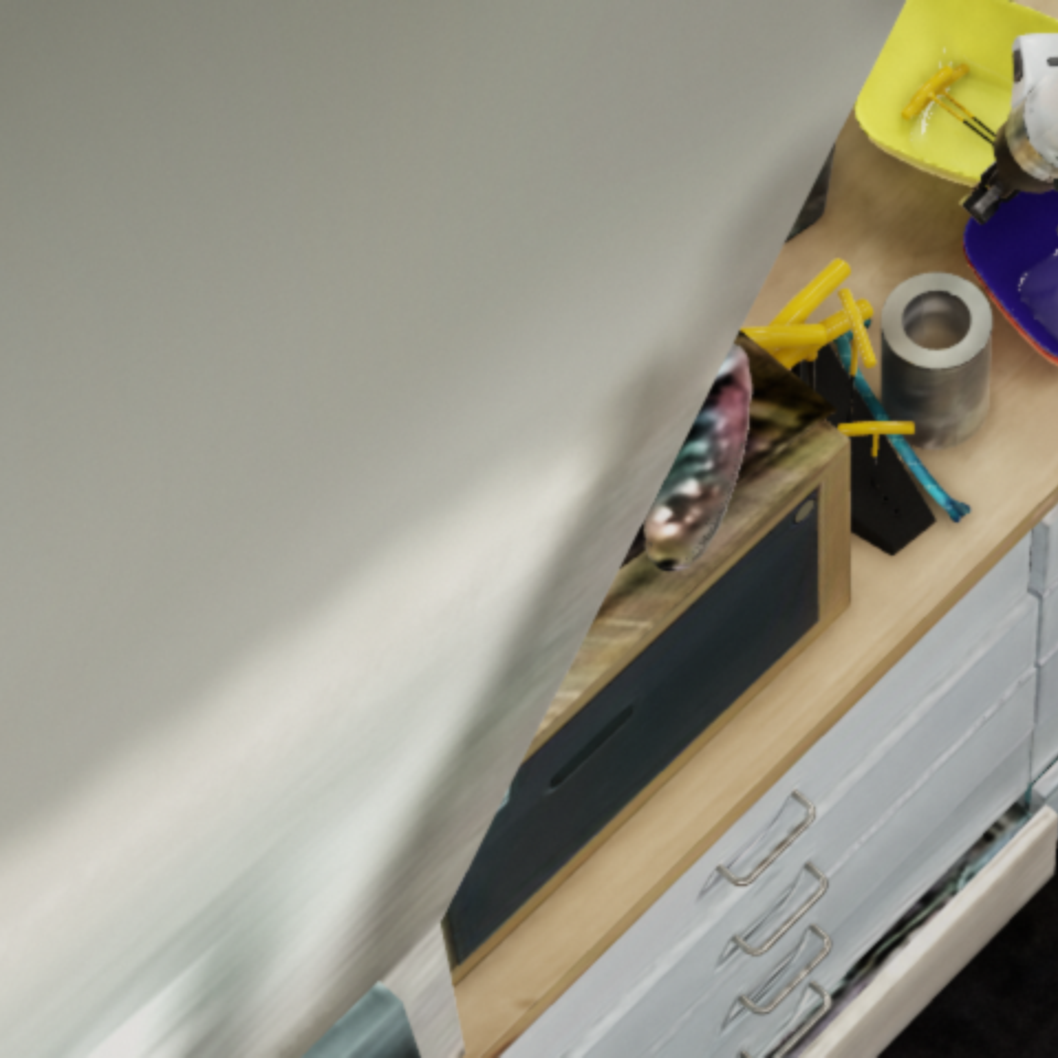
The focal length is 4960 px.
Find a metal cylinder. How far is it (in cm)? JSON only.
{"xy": [951, 347], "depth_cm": 458.5}
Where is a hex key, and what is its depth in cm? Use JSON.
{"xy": [805, 307], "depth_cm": 442.7}
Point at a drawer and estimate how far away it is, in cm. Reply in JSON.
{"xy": [699, 944], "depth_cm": 460.2}
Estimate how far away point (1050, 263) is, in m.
4.672
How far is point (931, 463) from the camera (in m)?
4.592
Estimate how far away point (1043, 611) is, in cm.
477.1
